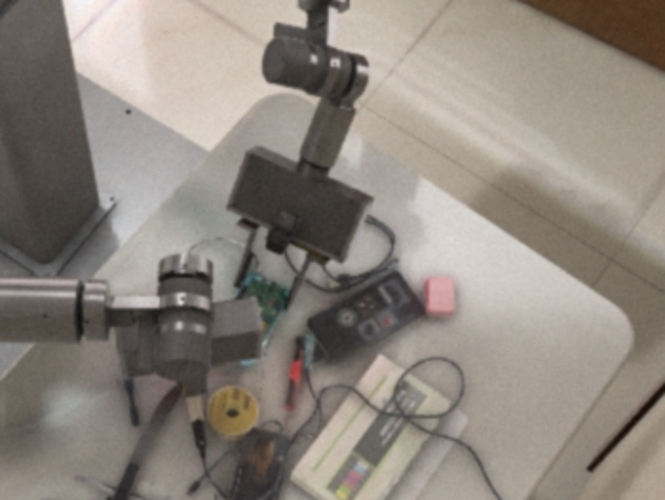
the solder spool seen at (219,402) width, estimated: 0.06 m
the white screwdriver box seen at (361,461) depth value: 1.53 m
